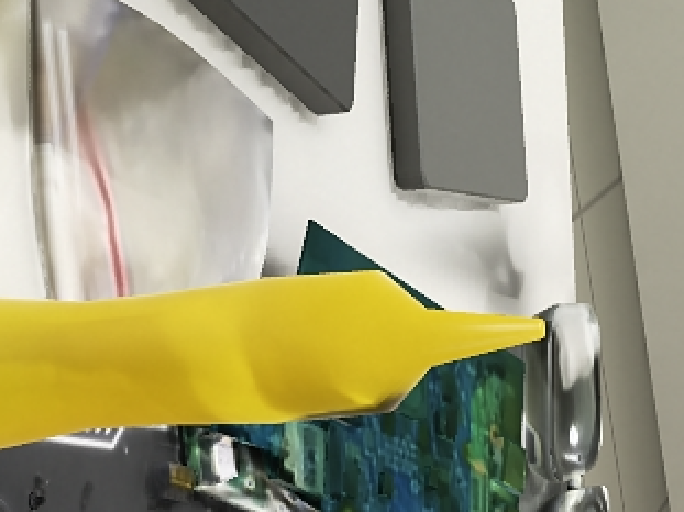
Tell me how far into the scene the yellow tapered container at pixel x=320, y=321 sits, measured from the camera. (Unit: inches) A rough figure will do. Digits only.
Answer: 19
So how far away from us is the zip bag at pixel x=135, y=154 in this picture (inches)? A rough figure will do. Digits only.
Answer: 25
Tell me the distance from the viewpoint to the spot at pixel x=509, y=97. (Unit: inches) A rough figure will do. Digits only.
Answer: 36
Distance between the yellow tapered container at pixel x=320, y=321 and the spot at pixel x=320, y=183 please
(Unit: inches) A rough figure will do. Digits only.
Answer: 12
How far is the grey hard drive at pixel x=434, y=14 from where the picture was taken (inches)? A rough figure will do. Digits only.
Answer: 34
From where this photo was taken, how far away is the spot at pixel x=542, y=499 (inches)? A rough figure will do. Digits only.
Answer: 36
